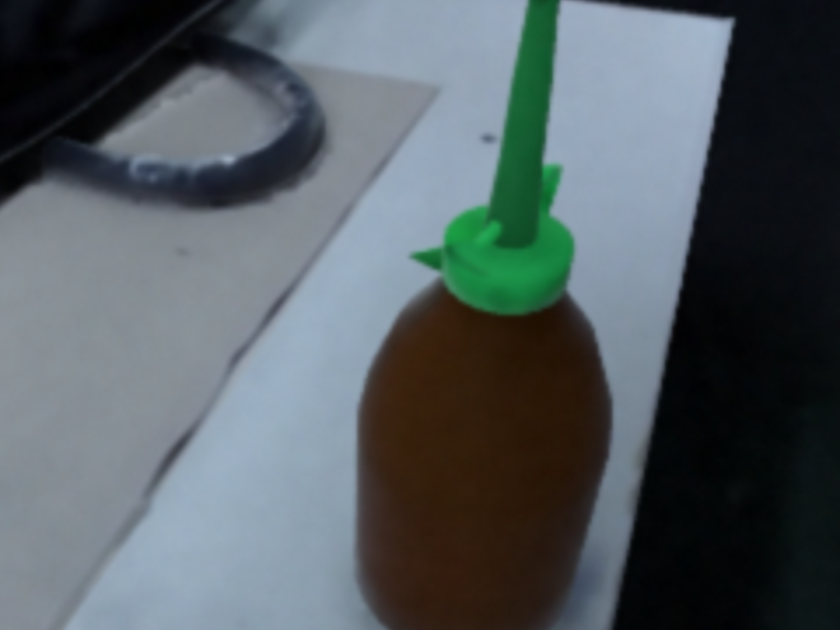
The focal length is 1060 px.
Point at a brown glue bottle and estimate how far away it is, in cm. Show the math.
Location: (509, 432)
Edge pixels: (357, 457), (601, 484)
Size in the image = √((601 − 357)² + (484 − 457)²) = 245 px
Actual size ≈ 5.7 cm
Depth = focal length × actual size / size in the image = 1060 × 5.7 / 245 = 24.7 cm
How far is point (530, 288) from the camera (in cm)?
21.1
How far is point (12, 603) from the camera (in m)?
0.296
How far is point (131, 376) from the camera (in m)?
0.359
